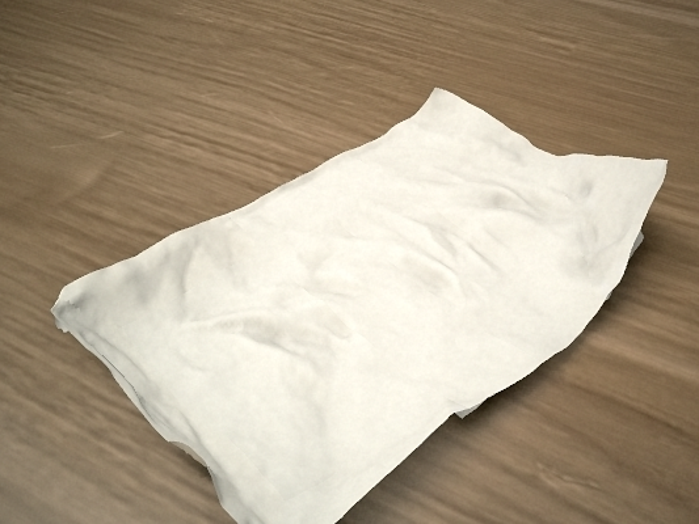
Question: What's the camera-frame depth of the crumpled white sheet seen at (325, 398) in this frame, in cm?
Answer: 20.5 cm, roughly.

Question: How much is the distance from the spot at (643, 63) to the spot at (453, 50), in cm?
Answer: That's roughly 7.3 cm.

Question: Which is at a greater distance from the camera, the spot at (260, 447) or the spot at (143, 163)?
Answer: The more distant is the spot at (143, 163).

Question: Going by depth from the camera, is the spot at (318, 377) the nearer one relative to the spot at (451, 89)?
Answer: Yes.

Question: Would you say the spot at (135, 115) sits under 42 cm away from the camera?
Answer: Yes.

